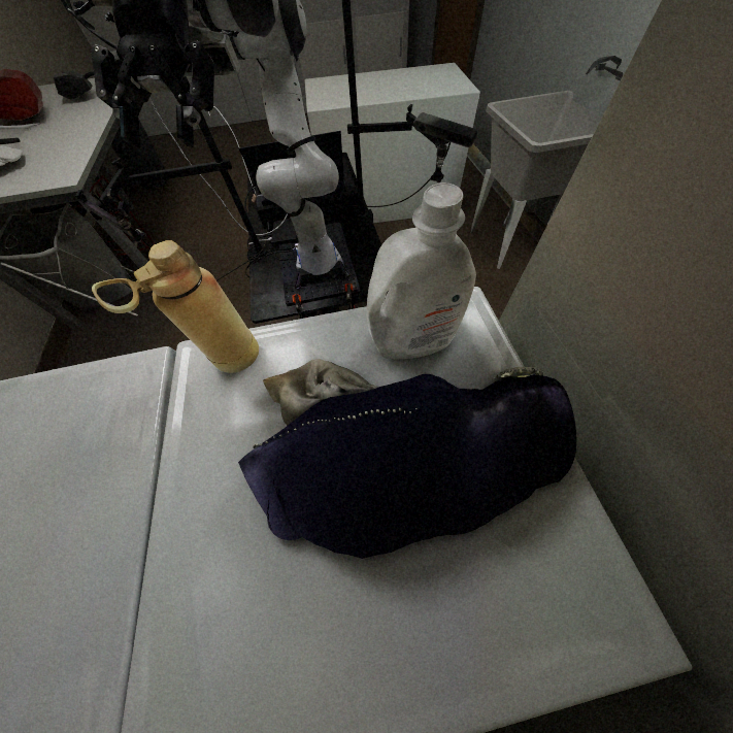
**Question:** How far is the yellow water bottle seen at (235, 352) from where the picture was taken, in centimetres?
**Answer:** Seen from the camera, the yellow water bottle seen at (235, 352) lies at a depth of 55.0 centimeters.

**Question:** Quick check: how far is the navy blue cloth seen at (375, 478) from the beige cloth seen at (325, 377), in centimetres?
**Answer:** The vector from the navy blue cloth seen at (375, 478) to the beige cloth seen at (325, 377) has a length of 24.9 centimeters.

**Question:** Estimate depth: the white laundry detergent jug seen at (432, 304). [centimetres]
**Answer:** The white laundry detergent jug seen at (432, 304) sits 46.5 centimeters from the camera.

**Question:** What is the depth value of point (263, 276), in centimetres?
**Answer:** The camera is separated from point (263, 276) by 129.2 centimeters.

